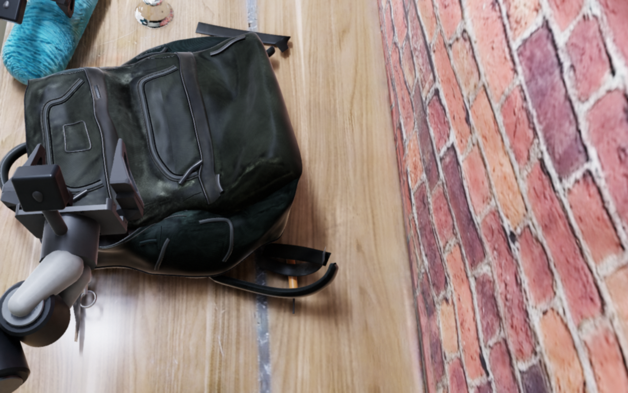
* **the silver hand bell at (163,10) range from camera (centimetres):** 130.9
* **depth at the point at (164,326) (centimetres):** 106.2
* **camera range to the point at (590,140) (centimetres):** 66.9
* **the point at (115,322) vs the point at (402,152) farther:** point at (402,152)
* **range to the point at (18,17) (centimetres):** 105.9
* **sensor-to-point at (475,356) distance (centimetres):** 94.7
* **the point at (583,379) observed depth (centimetres):** 71.1
* **measured distance the silver hand bell at (163,10) to the point at (590,140) (centimetres):** 91.0
